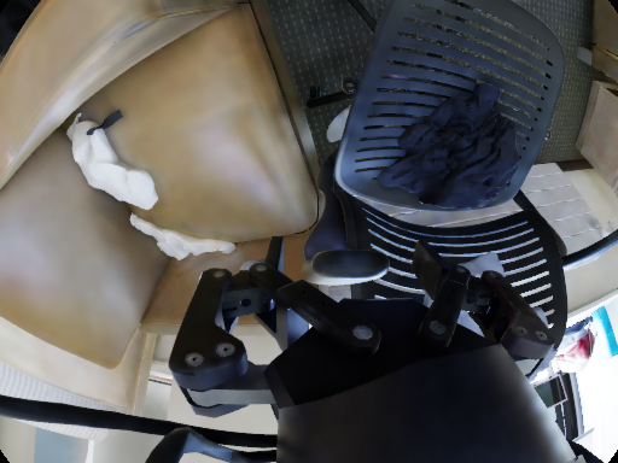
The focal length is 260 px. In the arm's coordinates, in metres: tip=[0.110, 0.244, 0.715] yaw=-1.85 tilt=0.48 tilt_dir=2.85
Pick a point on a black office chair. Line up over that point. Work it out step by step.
Black office chair: pixel (336, 230)
Where the gripper would land: (319, 45)
Offset right in the picture ≈ 0.020 m
Offset up in the picture ≈ -0.145 m
Picture right, in the arm's axes = (cos(yaw), sin(yaw)) = (cos(-1.85), sin(-1.85)) = (-0.276, -0.961)
Picture up, in the arm's axes = (-sin(yaw), cos(yaw)) = (0.961, -0.276)
Move = offset right · picture right + offset up · picture up = 0.020 · (-0.276, -0.961) + (-0.145) · (0.961, -0.276) = (-0.145, 0.021) m
Goal = tip + move = (0.110, 0.244) + (-0.145, 0.021) = (-0.035, 0.265) m
Distance to move = √((-0.145)² + 0.021²) = 0.147 m
Lined up before moving (within 0.02 m)? 0.147 ≥ 0.02, so no
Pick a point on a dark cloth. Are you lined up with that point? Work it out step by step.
Dark cloth: pixel (472, 135)
Where the gripper would land: (319, 45)
Offset right in the picture ≈ 0.280 m
Offset up in the picture ≈ -0.036 m
Picture right, in the arm's axes = (cos(yaw), sin(yaw)) = (cos(-1.85), sin(-1.85)) = (-0.276, -0.961)
Picture up, in the arm's axes = (-sin(yaw), cos(yaw)) = (0.961, -0.276)
Move = offset right · picture right + offset up · picture up = 0.280 · (-0.276, -0.961) + (-0.036) · (0.961, -0.276) = (-0.112, -0.259) m
Goal = tip + move = (0.110, 0.244) + (-0.112, -0.259) = (-0.002, -0.015) m
Distance to move = √((-0.112)² + (-0.259)²) = 0.282 m
Lined up (within 0.02 m)? 0.282 ≥ 0.02, so no
